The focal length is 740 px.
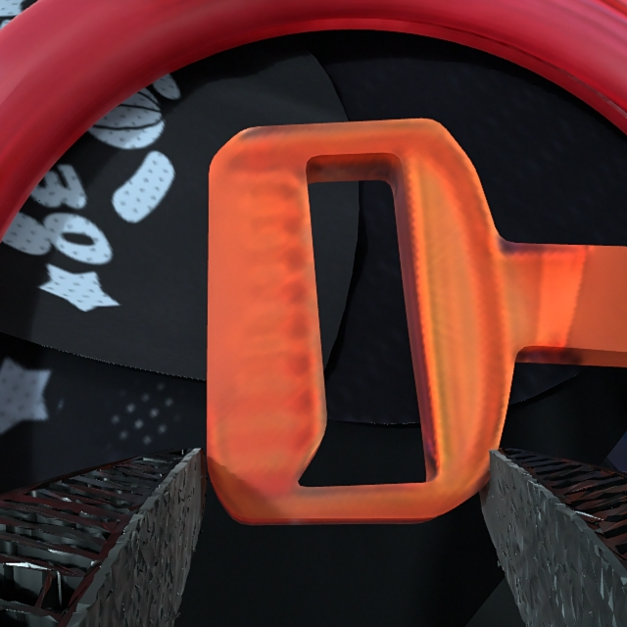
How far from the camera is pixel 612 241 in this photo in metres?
0.233

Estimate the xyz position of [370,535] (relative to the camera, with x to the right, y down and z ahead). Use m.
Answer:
(0.017, 0.065, 0.217)

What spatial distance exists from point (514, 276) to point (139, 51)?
0.137 meters

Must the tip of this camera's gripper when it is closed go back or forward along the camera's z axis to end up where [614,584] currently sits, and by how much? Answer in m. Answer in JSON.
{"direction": "back", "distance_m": 0.058}

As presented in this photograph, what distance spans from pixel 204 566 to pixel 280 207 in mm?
121

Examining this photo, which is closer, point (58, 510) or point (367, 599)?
point (58, 510)

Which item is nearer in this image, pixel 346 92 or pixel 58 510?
pixel 58 510

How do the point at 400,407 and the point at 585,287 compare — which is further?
the point at 400,407

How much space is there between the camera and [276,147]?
5.59 inches

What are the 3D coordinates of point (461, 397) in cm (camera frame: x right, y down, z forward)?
(2.6, 1.5, 13.1)

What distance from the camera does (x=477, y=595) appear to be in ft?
0.700

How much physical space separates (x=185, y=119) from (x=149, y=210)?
3.2cm

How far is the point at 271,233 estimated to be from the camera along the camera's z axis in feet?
0.453

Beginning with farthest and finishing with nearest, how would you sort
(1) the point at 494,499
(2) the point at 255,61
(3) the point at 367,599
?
(2) the point at 255,61
(3) the point at 367,599
(1) the point at 494,499

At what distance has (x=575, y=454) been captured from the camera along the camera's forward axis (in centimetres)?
22.3

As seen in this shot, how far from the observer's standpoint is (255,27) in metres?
0.226

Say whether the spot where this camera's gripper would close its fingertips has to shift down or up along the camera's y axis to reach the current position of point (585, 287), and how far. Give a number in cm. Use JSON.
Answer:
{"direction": "up", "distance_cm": 3.3}

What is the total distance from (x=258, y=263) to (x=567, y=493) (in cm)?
6.6

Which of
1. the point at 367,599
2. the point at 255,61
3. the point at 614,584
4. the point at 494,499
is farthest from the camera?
the point at 255,61

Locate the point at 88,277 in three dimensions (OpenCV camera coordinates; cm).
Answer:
(-6.7, -1.1, 22.2)

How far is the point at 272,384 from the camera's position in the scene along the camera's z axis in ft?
0.432

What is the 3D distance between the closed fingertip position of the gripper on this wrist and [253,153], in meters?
0.062

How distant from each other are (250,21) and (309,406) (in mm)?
140

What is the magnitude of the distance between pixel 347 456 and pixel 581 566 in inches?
5.28

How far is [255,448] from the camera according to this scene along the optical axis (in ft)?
0.424

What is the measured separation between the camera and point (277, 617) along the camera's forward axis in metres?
0.211

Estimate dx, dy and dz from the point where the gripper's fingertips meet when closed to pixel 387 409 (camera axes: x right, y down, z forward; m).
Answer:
(0.016, 0.000, 0.080)
